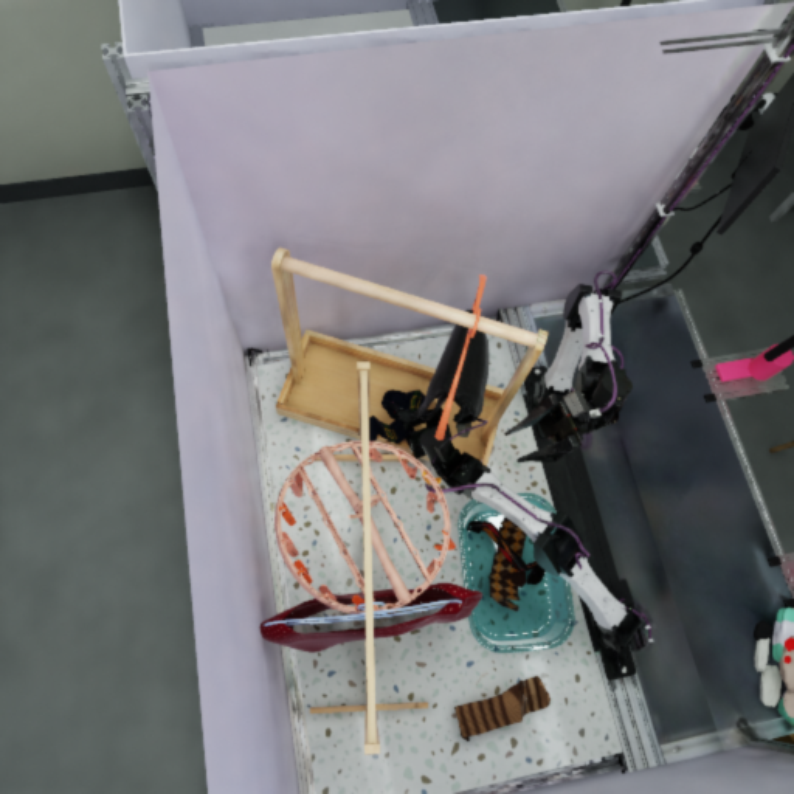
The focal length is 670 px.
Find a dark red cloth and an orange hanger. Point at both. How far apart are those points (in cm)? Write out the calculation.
Dark red cloth: at (323, 639), depth ≈ 129.1 cm
Orange hanger: at (441, 436), depth ≈ 137.1 cm
Gap across the image ≈ 45.2 cm
Depth gap = 137.1 − 129.1 = 8.0 cm
Distance = √(gap across the image² + depth gap²) = √(45.2² + 8.0²) = 45.9 cm
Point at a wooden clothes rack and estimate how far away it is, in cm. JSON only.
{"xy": [332, 386], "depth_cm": 180.1}
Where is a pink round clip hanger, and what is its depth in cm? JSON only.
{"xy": [300, 576], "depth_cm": 117.4}
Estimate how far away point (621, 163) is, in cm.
140.2
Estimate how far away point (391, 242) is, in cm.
149.2
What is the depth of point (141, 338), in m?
2.659
